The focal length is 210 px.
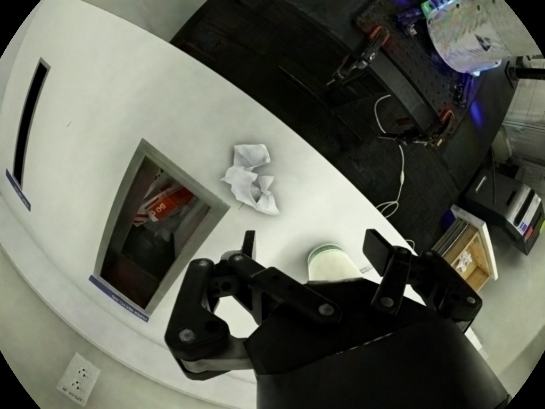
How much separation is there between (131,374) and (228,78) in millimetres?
1247

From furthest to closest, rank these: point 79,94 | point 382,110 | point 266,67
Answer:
point 382,110, point 266,67, point 79,94

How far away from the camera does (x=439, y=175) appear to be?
1.152 m

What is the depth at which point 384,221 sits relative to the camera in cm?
30.7

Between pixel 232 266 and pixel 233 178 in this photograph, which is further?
pixel 233 178

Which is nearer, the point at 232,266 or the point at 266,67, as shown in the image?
the point at 232,266

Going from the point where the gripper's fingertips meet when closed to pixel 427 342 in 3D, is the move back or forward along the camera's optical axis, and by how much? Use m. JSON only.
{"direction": "back", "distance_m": 0.141}

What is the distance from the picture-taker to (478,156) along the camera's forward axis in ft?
1.134

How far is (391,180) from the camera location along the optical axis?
1.162 meters

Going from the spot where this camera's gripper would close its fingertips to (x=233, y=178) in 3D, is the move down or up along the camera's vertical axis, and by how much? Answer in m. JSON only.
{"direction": "up", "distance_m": 0.052}

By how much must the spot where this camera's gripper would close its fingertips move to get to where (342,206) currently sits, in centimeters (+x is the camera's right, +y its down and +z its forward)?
(7.1, -2.1, 12.6)

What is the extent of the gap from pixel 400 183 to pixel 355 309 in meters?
1.350

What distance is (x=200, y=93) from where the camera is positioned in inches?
9.36

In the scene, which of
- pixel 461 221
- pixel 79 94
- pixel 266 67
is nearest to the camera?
pixel 79 94

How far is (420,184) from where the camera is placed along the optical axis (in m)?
1.174

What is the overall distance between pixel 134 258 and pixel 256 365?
661 millimetres

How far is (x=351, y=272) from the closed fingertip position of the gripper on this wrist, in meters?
0.107

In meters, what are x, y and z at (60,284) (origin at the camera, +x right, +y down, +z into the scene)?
(-0.544, 0.205, 0.322)

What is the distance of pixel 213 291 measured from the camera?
0.343 feet

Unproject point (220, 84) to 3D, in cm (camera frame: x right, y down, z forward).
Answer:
(-6.6, -15.1, 23.5)

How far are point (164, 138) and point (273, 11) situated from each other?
3.642 ft

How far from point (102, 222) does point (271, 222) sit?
30.5 centimetres

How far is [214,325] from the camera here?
68mm

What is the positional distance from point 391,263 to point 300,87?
3.582 ft

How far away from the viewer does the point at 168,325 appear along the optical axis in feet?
0.206

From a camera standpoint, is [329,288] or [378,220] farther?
[378,220]

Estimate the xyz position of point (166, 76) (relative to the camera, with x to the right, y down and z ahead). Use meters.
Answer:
(-0.142, -0.171, 0.226)
